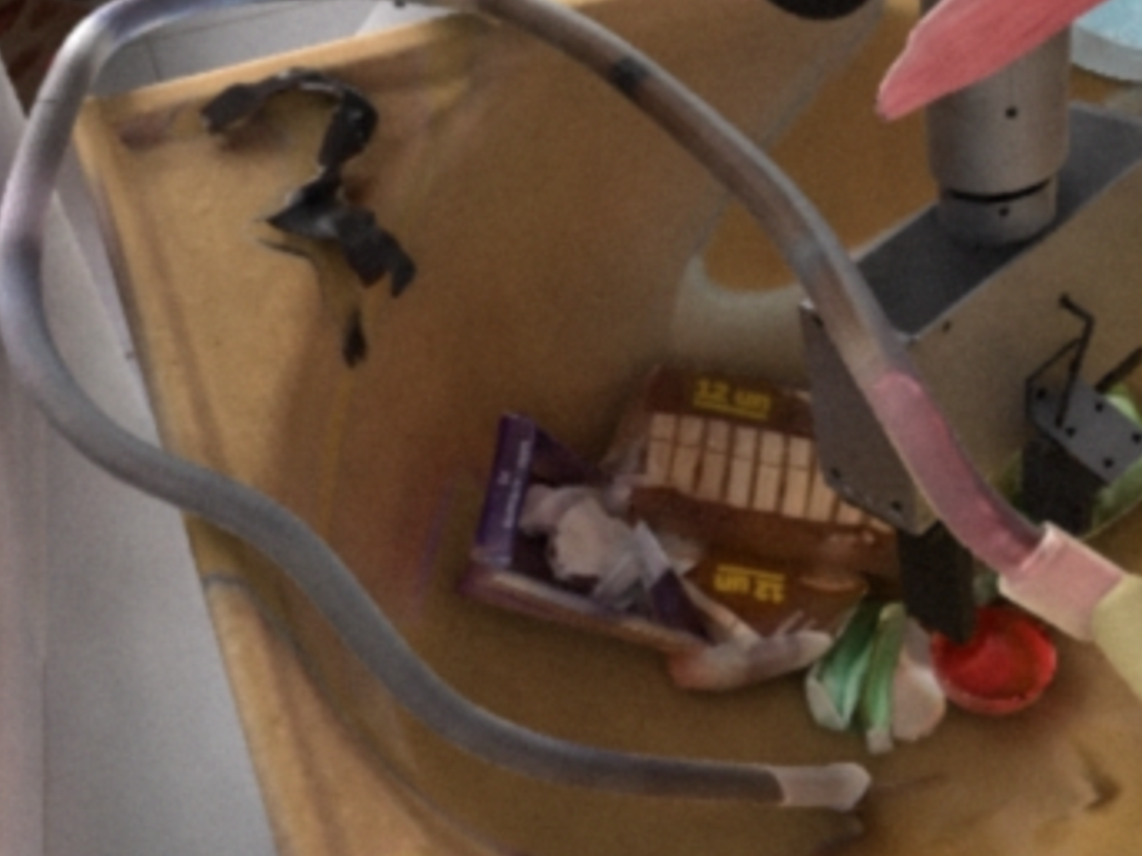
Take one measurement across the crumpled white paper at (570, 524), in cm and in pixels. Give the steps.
Actual size ≈ 6.0 cm
Endpoints: (541, 484), (620, 590)
Size in the image = √((620 − 541)² + (590 − 484)²) = 132 px
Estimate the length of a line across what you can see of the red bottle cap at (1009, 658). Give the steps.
Actual size ≈ 5.4 cm
Endpoints: (930, 658), (1055, 658)
Size in the image = 1055 − 930 = 125 px
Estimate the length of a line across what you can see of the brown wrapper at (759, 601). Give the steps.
Actual size ≈ 6.3 cm
Endpoints: (744, 686), (769, 554)
Size in the image = √((769 − 744)² + (686 − 554)²) = 134 px
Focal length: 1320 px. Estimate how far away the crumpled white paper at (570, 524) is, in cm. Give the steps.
Depth = focal length × actual size ÷ size in the image = 1320 × 6.0 ÷ 132 = 60.0 cm
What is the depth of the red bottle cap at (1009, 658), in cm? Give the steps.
Depth = focal length × actual size ÷ size in the image = 1320 × 5.4 ÷ 125 = 57.0 cm
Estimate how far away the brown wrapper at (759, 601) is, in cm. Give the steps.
Depth = focal length × actual size ÷ size in the image = 1320 × 6.3 ÷ 134 = 62.1 cm
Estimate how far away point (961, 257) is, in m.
0.421
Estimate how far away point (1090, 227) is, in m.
0.431
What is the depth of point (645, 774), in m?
0.486
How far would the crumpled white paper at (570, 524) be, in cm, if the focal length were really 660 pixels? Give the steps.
Depth = focal length × actual size ÷ size in the image = 660 × 6.0 ÷ 132 = 30.0 cm
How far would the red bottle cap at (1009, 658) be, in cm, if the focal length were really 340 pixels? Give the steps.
Depth = focal length × actual size ÷ size in the image = 340 × 5.4 ÷ 125 = 14.7 cm
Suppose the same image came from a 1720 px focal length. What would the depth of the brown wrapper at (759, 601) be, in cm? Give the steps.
Depth = focal length × actual size ÷ size in the image = 1720 × 6.3 ÷ 134 = 80.9 cm
